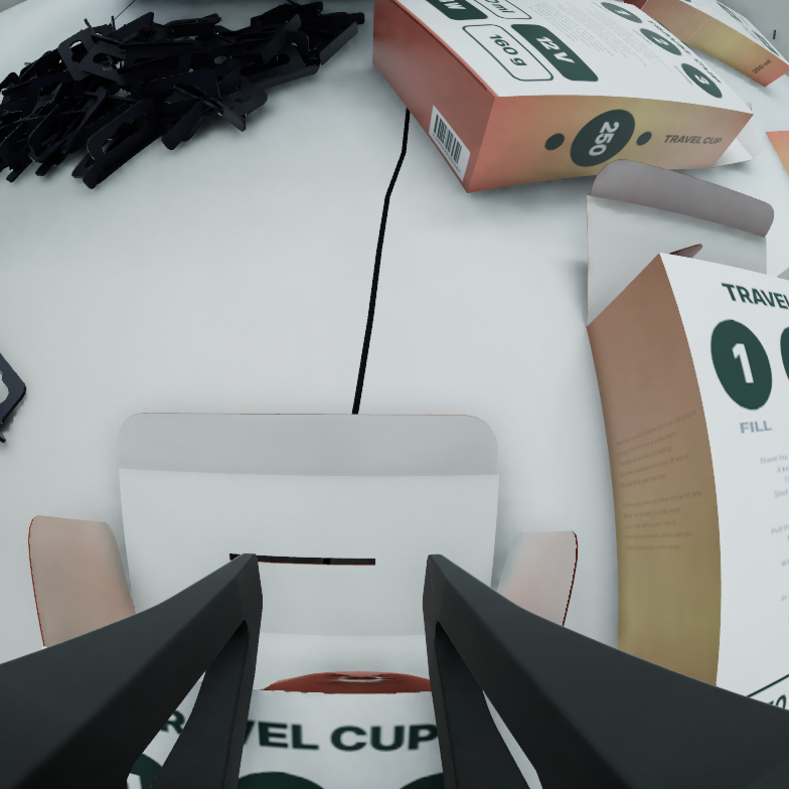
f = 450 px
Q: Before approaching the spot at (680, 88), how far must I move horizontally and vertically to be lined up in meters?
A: Move 0.162m to the right and 0.169m up.
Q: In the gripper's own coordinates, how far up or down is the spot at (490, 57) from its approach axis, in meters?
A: The gripper's vertical error to the spot at (490, 57), expressed in its own frame, is 0.151m up.
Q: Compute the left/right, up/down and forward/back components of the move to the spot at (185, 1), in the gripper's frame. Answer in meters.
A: You'd move 0.138m to the left, 0.315m up and 0.266m forward.
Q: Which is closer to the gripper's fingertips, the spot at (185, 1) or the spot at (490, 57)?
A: The spot at (490, 57) is the nearer one.
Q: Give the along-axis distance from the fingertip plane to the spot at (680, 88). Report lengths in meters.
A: The spot at (680, 88) is 0.100m ahead.
